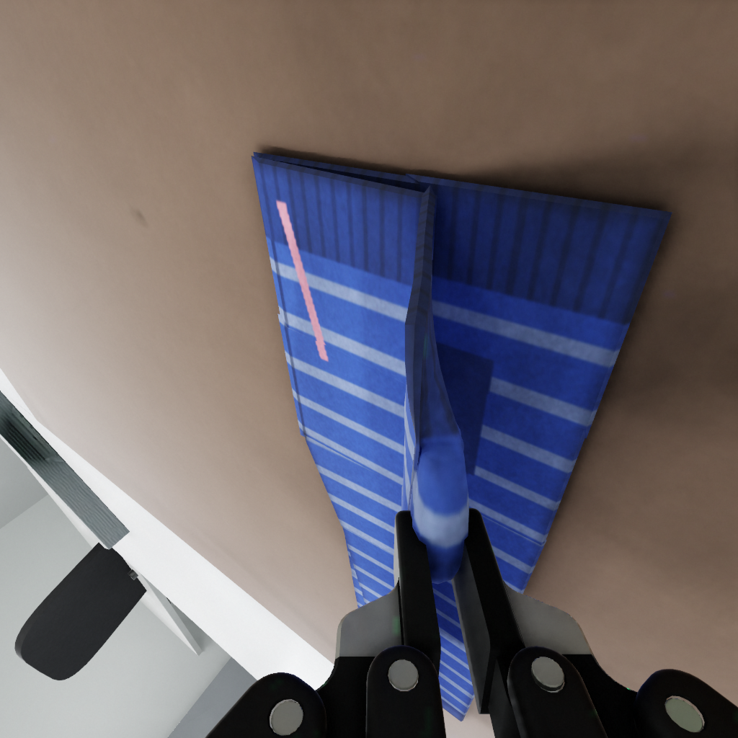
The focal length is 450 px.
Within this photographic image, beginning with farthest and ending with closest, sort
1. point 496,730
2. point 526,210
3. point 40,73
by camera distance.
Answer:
point 40,73 → point 526,210 → point 496,730

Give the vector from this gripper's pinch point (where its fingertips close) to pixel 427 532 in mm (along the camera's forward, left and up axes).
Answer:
(-17, 4, 8)

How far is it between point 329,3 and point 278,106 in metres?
0.039

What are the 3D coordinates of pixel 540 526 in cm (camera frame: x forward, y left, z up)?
(20.3, -7.7, -7.0)

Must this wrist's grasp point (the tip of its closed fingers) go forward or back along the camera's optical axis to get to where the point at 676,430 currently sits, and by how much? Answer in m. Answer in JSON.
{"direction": "forward", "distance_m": 0.027}

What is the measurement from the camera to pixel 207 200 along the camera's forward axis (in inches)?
8.51

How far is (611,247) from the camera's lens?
0.401ft

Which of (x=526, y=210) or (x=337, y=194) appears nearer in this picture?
(x=526, y=210)

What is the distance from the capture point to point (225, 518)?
510 mm

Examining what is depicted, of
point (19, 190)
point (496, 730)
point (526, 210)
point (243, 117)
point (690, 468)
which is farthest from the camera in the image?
point (19, 190)

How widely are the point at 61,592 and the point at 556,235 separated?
6.188 ft

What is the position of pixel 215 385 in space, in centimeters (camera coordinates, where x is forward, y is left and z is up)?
(32.8, 11.1, -1.2)

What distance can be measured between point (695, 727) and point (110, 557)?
1969 mm

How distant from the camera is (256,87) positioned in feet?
0.540

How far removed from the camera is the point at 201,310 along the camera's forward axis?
279 mm

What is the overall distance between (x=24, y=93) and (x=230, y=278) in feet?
0.528

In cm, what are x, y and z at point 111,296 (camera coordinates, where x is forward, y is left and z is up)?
(34.5, 19.6, 5.5)

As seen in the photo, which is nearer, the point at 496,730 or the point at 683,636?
the point at 496,730

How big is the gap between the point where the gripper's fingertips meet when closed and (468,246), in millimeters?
90

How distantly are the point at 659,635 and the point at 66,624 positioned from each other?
6.351 ft

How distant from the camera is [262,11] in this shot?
0.147 meters

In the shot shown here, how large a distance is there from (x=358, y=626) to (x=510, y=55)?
138 mm

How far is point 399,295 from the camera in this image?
166 mm

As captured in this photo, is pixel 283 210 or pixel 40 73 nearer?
pixel 283 210

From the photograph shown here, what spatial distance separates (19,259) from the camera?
418 millimetres

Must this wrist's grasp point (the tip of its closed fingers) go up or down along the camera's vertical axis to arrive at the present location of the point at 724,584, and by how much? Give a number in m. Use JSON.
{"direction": "down", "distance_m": 0.036}

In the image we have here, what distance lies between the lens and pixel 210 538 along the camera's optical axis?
0.610 meters
